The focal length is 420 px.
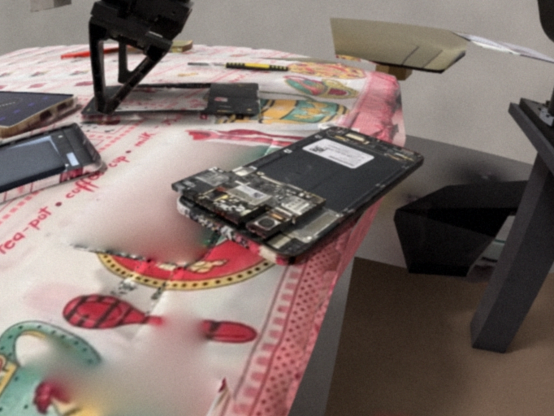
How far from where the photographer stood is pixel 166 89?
37.7cm

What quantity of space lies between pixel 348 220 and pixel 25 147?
0.724 feet

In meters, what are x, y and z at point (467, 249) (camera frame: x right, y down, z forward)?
(0.238, 0.048, 0.487)

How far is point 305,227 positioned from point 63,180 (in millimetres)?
143

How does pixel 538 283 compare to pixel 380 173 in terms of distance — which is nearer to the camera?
pixel 380 173

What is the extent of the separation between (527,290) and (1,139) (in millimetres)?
520

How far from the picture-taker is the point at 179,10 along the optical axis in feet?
0.904

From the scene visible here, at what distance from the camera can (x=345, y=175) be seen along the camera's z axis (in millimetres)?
231

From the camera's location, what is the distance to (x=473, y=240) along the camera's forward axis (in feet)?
1.673

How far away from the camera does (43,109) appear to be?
1.053 ft

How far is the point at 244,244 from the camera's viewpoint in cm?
17.6

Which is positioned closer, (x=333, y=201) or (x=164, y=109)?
(x=333, y=201)

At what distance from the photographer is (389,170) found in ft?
0.790

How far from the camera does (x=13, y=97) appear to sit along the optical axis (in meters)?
0.359

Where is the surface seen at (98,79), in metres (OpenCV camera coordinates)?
(-0.136, -0.100, 0.292)

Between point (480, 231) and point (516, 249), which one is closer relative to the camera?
point (516, 249)

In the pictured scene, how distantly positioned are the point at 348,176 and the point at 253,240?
8.1 centimetres
